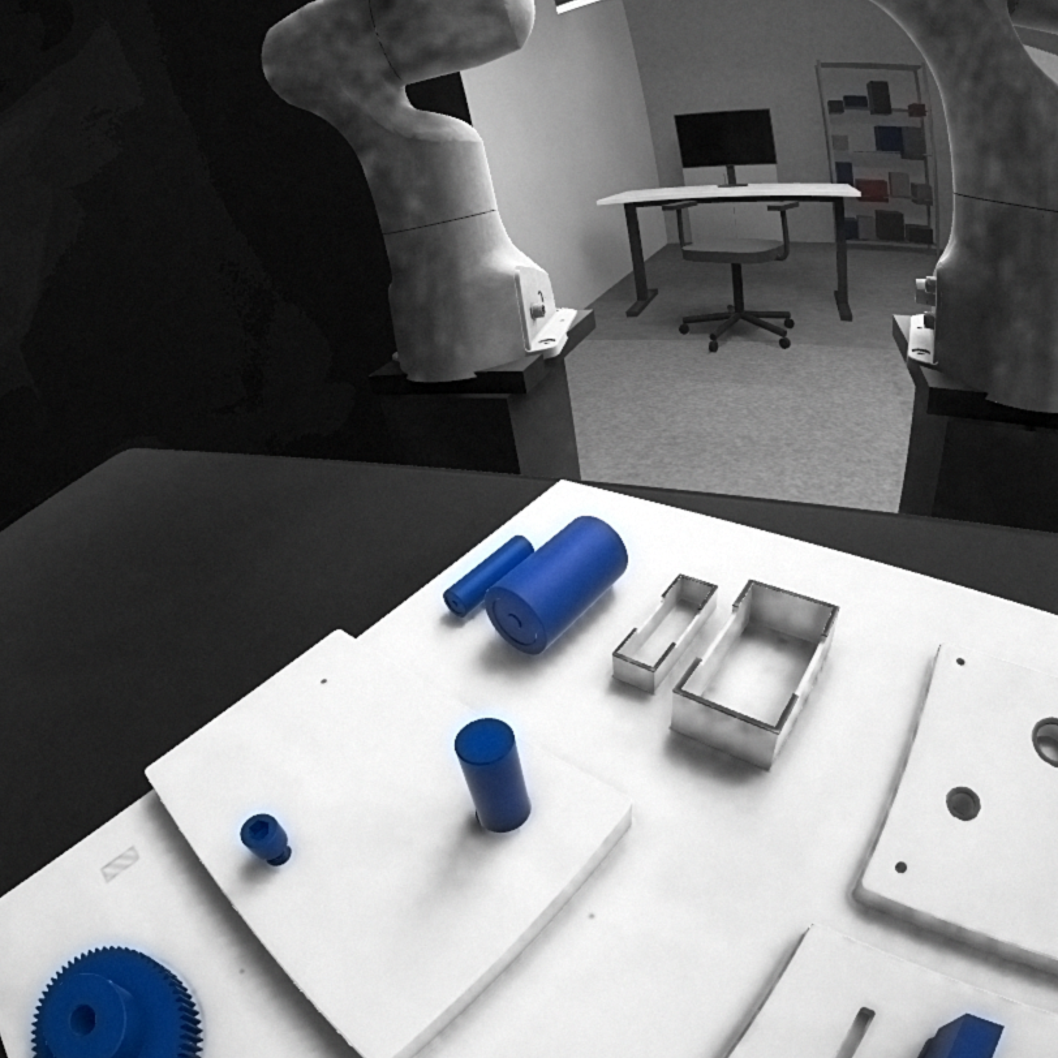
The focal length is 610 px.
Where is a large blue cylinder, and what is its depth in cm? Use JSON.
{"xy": [553, 575], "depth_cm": 23.5}
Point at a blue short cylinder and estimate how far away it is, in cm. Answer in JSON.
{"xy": [482, 742], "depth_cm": 15.2}
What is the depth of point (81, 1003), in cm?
11.7
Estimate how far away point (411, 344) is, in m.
0.555
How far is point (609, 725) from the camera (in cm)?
20.4
